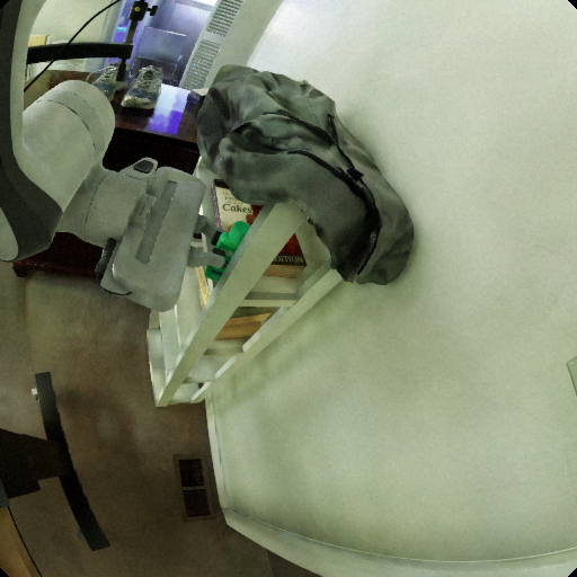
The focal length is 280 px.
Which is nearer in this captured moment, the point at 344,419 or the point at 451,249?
the point at 451,249

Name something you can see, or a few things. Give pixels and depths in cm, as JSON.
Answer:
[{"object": "green shampoo bottle", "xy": [241, 229], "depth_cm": 30.9}, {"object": "blue grey sneaker", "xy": [152, 88], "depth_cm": 62.0}]

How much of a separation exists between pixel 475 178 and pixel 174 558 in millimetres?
1326

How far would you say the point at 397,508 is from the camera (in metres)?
0.27

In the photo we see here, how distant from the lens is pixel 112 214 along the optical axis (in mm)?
234

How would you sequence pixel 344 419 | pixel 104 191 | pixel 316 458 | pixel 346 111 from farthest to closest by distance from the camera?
1. pixel 346 111
2. pixel 316 458
3. pixel 344 419
4. pixel 104 191

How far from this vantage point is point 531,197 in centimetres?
19.3

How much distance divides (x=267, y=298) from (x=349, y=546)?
45.2 centimetres

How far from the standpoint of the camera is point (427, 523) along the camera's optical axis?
224mm

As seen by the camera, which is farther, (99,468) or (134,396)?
(134,396)

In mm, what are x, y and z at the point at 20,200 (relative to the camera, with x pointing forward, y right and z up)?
(107, -166, 55)

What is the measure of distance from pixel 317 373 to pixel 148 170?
16.17 inches

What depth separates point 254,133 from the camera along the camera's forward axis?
0.25m

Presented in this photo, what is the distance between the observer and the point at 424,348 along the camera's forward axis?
297 millimetres

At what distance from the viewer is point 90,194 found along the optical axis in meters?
0.22

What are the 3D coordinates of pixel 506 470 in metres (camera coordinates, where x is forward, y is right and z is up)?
(0.172, 0.219, -0.183)

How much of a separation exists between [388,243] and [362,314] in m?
0.12

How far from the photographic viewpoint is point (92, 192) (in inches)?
8.68
